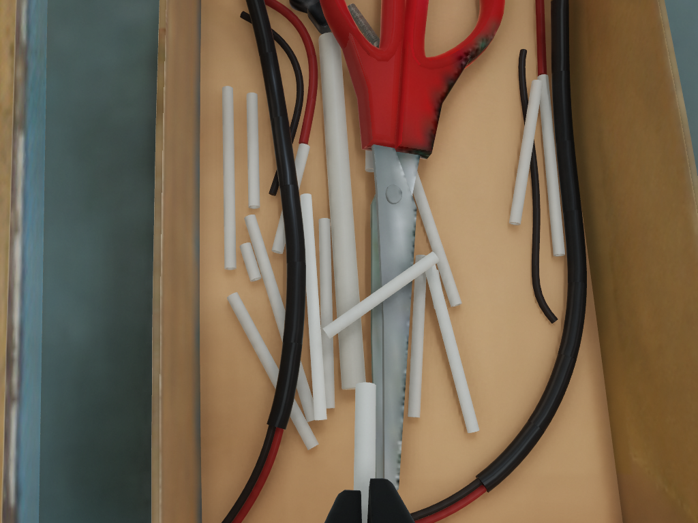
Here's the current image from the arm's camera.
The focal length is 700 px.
| point (x=273, y=489) depth | 20.2 cm. |
| camera depth of the white sleeve at (x=454, y=296) | 21.4 cm. |
| depth order point (x=695, y=208) vs the red scissors at (x=397, y=82) - farther | The red scissors at (x=397, y=82). |
| closer one (the long white rod at (x=333, y=128), point (x=168, y=321)) | Point (x=168, y=321). |
| greater camera distance (point (x=660, y=97), the wire at (x=287, y=185)) | The wire at (x=287, y=185). |
| distance camera to point (x=671, y=445) | 17.9 cm. |
| point (x=257, y=65) distance to camera | 23.4 cm. |
| sensor-to-point (x=647, y=41) distance | 18.7 cm. |
